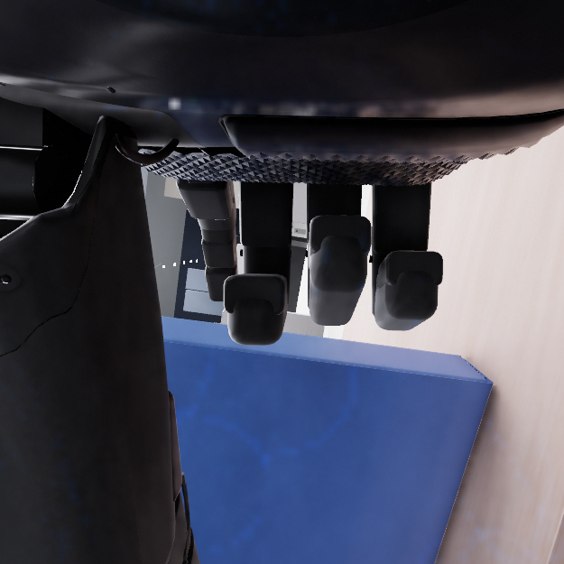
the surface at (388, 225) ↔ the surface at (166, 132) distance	8.2 cm.
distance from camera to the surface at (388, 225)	13.1 cm.
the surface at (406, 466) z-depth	25.9 cm.
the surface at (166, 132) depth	6.3 cm.
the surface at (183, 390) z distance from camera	23.8 cm.
